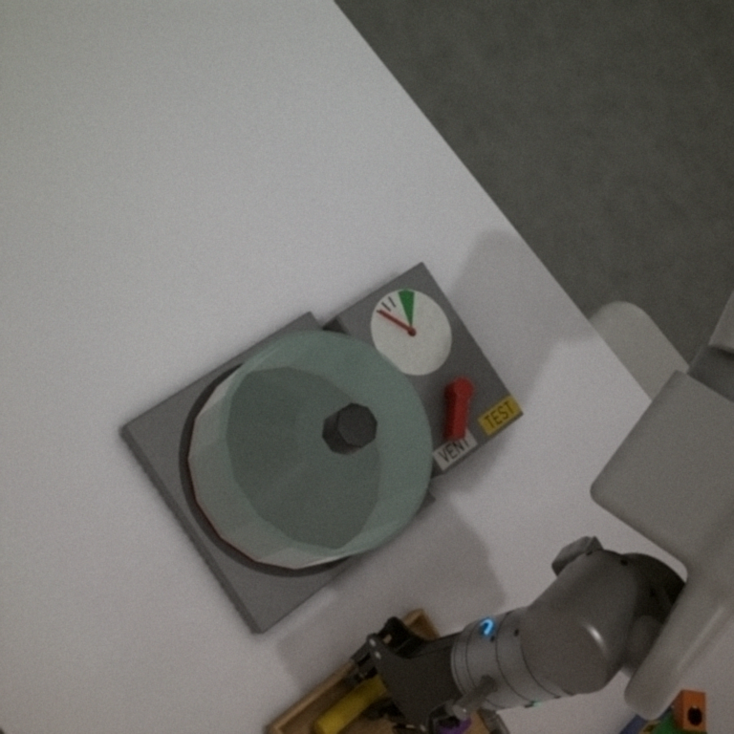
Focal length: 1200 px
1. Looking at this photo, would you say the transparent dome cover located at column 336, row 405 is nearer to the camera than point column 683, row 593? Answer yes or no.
No
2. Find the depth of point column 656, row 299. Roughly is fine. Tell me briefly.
It's roughly 211 cm from the lens.
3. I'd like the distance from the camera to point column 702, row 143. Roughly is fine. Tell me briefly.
Roughly 226 cm from the viewpoint.
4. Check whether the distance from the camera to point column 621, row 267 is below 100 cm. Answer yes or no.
No
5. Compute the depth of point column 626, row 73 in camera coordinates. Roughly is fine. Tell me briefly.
I'd estimate 223 cm.
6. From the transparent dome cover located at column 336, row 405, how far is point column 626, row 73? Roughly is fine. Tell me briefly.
Estimated: 159 cm.
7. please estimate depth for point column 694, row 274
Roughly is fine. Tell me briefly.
Somewhere near 216 cm.
